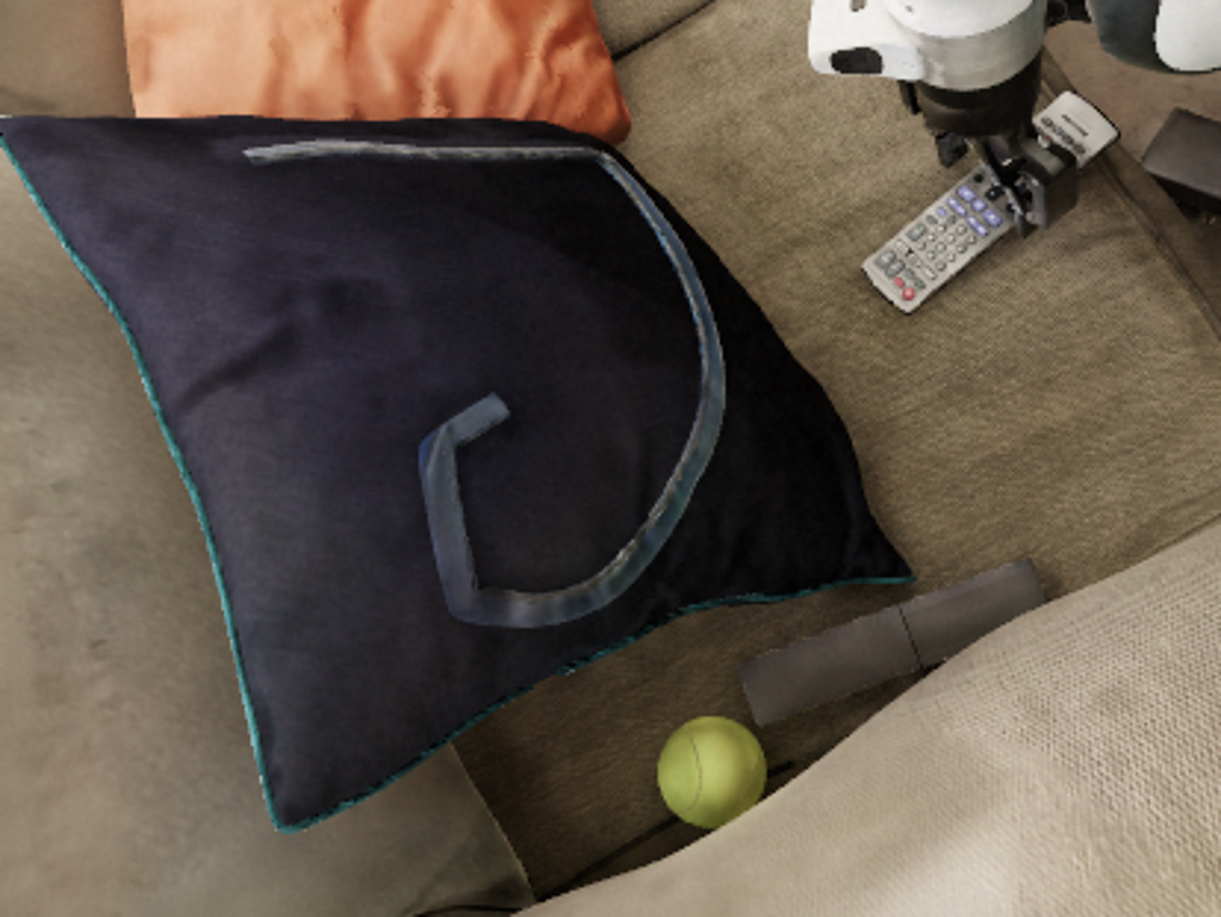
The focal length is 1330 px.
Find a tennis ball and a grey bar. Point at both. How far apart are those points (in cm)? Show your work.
Tennis ball: at (721, 765), depth ~ 76.7 cm
Grey bar: at (877, 638), depth ~ 79.3 cm
Gap across the image ~ 11.5 cm
Depth gap = 79.3 - 76.7 = 2.6 cm
Total distance = sqrt(gap across the image**2 + depth gap**2) = sqrt(11.5**2 + 2.6**2) = 11.8 cm
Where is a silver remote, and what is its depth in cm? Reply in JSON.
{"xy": [980, 201], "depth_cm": 89.4}
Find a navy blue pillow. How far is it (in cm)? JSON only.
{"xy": [361, 455], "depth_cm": 60.5}
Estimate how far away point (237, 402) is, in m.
0.615
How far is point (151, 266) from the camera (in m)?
0.650
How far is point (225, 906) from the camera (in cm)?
59.8
